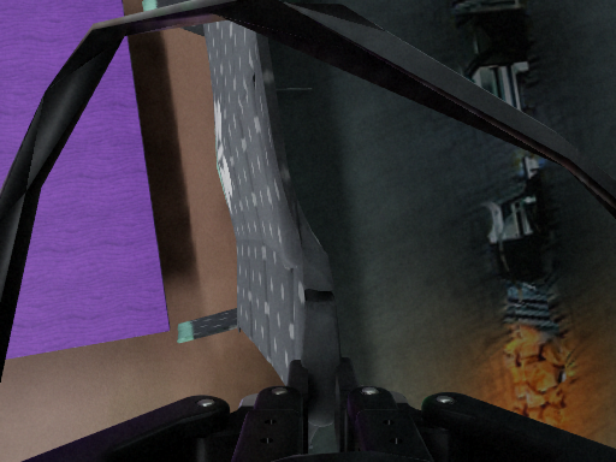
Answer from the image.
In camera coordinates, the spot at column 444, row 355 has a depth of 1.65 m.
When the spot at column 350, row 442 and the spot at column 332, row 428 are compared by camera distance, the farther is the spot at column 332, row 428.
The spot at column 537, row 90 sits 1.72 m from the camera.
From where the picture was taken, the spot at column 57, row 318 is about 0.63 m away.
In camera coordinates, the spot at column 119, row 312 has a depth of 0.65 m.
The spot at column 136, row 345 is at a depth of 0.75 m.
